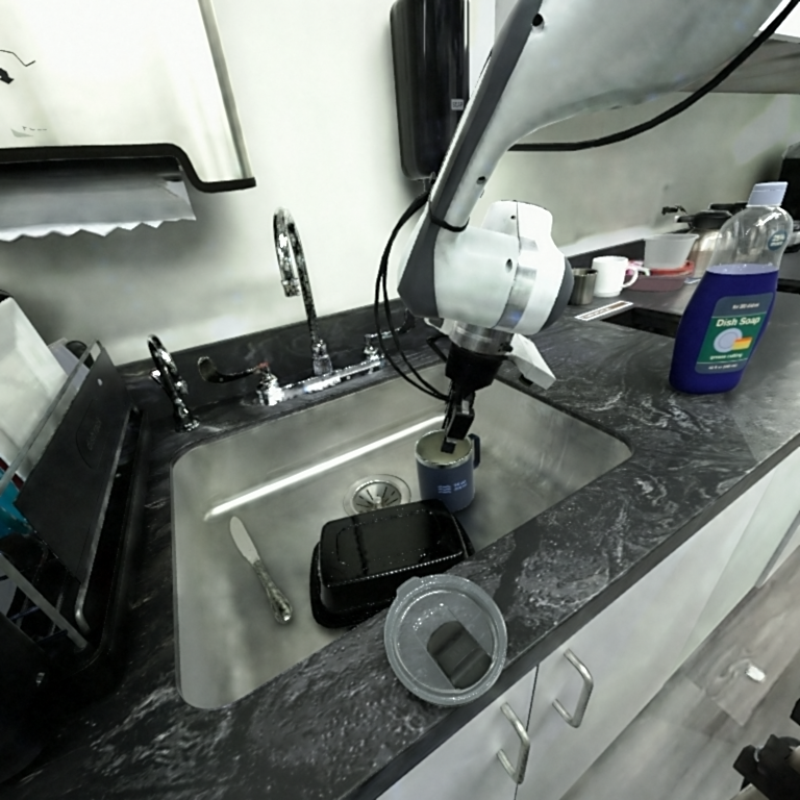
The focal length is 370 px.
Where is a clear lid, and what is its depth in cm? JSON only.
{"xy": [422, 632], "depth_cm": 28.1}
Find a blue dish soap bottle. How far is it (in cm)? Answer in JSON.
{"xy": [711, 352], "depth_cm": 50.7}
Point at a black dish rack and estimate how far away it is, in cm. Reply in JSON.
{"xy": [51, 598], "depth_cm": 33.2}
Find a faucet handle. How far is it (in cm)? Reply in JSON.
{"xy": [211, 373], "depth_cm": 57.7}
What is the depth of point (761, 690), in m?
0.93
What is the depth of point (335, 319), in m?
0.72
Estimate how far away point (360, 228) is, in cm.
69.8
